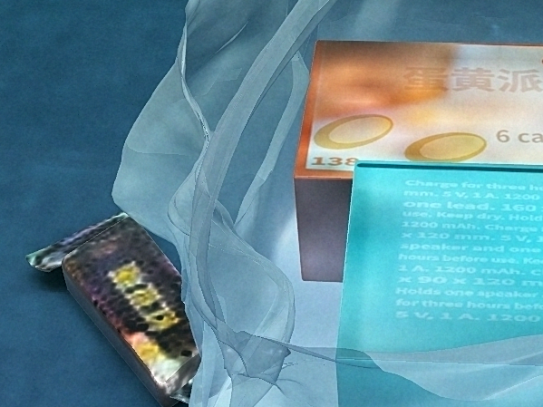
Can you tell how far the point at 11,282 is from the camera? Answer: 72.6 cm.
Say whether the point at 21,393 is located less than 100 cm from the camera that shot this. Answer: Yes.
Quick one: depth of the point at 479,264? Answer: 51.7 cm.
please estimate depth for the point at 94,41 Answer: 87.3 cm.
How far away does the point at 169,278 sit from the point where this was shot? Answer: 68.5 cm.
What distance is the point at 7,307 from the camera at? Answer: 71.3 cm.
